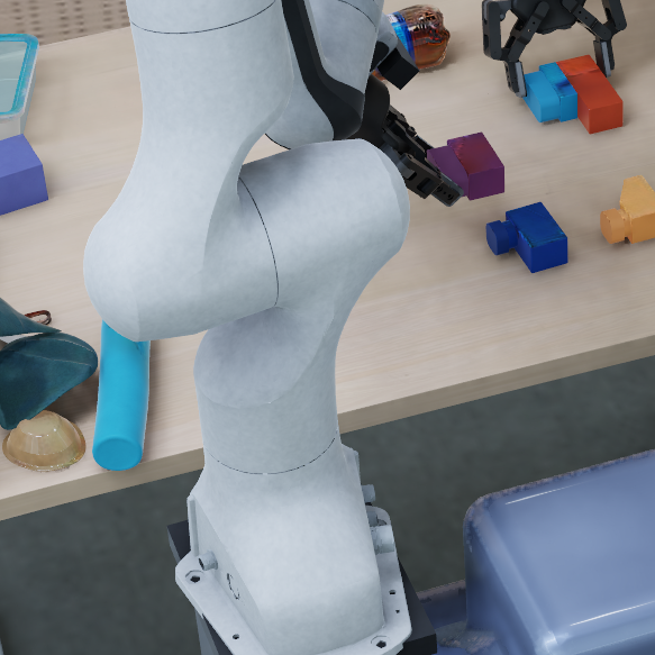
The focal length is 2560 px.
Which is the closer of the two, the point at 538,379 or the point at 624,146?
the point at 538,379

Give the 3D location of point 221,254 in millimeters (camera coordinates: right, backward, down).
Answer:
(-77, -1870, -53)

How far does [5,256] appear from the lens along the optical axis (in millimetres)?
2510

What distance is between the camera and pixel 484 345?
235.7cm

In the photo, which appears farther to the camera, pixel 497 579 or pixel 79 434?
pixel 79 434

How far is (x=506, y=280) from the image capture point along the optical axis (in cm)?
242.8

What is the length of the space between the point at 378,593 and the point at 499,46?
2.487 feet

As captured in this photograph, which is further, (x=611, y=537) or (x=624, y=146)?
(x=624, y=146)

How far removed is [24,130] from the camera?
267.1cm

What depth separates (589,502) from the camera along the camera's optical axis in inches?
84.52

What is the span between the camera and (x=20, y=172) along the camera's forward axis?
254.0 centimetres

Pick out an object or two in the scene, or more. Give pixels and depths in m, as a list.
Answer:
- red toy block (607,103): 2.581 m
- dark blue toy block (545,236): 2.423 m
- long blue rolled package (108,437): 2.234 m
- orange toy block (631,217): 2.436 m
- purple toy block (474,160): 2.423 m

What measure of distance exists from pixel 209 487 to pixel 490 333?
40.9 cm

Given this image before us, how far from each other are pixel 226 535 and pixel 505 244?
1.729 ft

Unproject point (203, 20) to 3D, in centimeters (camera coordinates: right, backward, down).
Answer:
(-8.7, -179.1, -21.5)

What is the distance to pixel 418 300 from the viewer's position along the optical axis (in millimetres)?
2414

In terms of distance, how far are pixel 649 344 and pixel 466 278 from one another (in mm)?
192

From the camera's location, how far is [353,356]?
235.8 centimetres
